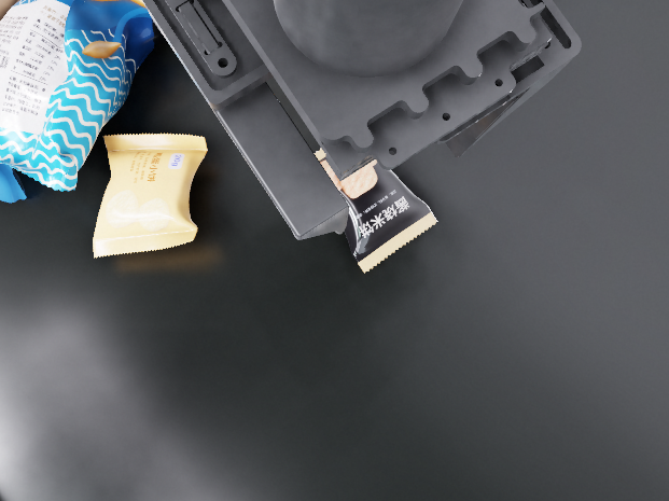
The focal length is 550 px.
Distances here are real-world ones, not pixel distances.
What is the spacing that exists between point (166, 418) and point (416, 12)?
0.857 ft

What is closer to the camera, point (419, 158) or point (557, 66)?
point (557, 66)

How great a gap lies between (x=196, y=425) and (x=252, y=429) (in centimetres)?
3.3

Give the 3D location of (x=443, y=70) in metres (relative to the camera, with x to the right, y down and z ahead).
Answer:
(0.033, -0.054, 0.170)

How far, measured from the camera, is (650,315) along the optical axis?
0.317m

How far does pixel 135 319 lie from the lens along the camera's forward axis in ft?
1.072

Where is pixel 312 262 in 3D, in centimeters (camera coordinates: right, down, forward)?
(-1.3, 0.7, 33.2)

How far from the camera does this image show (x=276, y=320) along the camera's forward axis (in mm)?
324

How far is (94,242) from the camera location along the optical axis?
0.323 meters

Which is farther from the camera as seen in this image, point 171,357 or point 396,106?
point 171,357

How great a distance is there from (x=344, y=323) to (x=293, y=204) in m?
0.149

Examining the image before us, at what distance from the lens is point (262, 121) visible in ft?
0.621

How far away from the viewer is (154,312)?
32.7 cm

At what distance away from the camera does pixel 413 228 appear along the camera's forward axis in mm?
332

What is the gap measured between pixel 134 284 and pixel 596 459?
0.280m

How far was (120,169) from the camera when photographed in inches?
12.77

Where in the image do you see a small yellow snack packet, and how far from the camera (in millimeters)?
[151, 191], 314 millimeters
